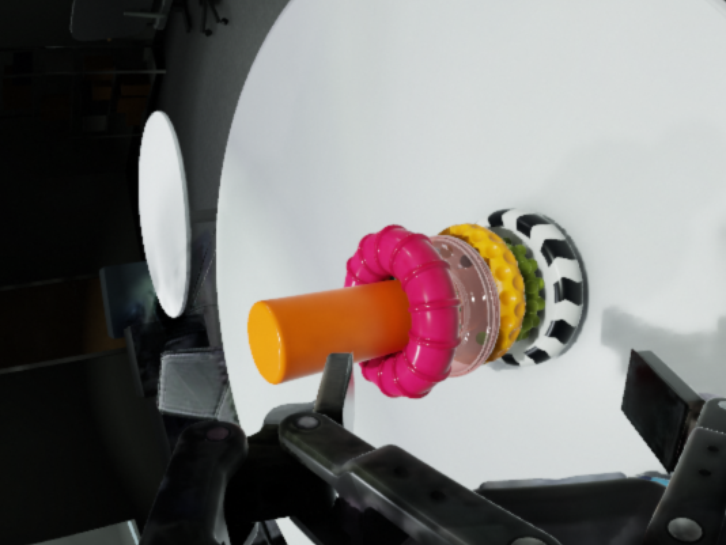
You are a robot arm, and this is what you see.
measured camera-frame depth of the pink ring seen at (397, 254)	27.3 cm.
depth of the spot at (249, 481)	10.4 cm.
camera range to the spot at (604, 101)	28.6 cm.
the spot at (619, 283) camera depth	29.6 cm.
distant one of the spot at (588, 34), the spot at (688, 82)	The spot at (588, 34).
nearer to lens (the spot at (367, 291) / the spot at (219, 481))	The spot at (219, 481).
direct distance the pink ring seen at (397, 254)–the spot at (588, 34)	18.0 cm.
